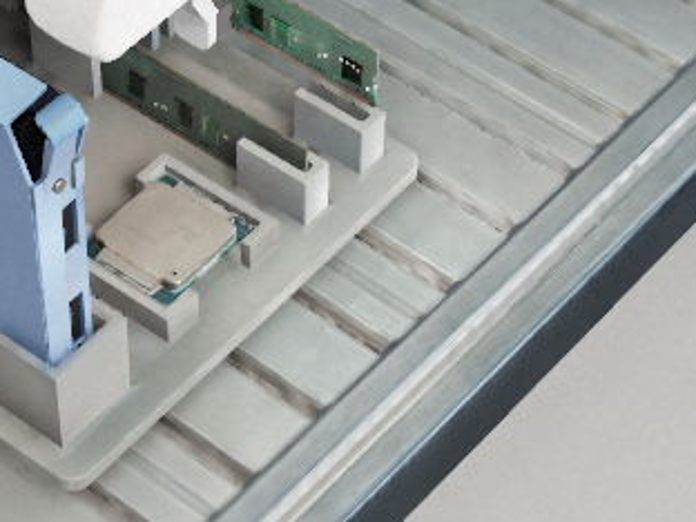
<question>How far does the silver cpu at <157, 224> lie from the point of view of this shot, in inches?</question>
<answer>36.5 inches</answer>
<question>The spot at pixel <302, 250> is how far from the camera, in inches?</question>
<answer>37.0 inches</answer>
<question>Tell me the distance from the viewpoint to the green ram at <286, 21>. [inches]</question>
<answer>37.7 inches</answer>
